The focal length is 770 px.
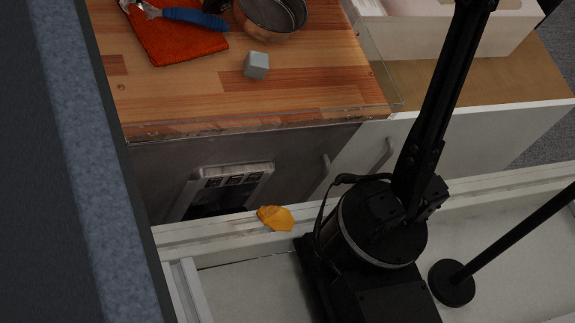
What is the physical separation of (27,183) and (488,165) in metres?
1.040

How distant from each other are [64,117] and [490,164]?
109.2cm

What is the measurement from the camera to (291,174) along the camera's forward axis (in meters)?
1.105

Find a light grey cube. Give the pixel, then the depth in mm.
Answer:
(251, 61), 919 mm

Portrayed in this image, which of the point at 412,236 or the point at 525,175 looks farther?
the point at 525,175

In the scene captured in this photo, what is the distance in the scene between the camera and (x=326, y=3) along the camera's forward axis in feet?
3.494

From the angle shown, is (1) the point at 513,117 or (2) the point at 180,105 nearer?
(2) the point at 180,105

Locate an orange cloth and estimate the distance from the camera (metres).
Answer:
[163, 32], 0.913 metres

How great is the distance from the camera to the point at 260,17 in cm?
99.8

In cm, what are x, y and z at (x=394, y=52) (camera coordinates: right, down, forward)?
(16.0, -16.3, 115.8)

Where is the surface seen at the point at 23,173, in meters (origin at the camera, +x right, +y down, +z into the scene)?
(-0.183, 0.008, 0.536)

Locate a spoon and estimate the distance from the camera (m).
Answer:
(195, 14), 0.928 m

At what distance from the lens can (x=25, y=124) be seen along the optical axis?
1.691 ft

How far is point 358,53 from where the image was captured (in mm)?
1034

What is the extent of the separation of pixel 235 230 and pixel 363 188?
145mm

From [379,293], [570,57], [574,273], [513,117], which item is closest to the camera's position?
[379,293]

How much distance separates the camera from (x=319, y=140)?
103.9cm

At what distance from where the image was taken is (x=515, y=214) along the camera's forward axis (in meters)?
1.038

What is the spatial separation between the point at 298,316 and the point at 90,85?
0.447m

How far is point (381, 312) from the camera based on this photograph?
73.3 centimetres
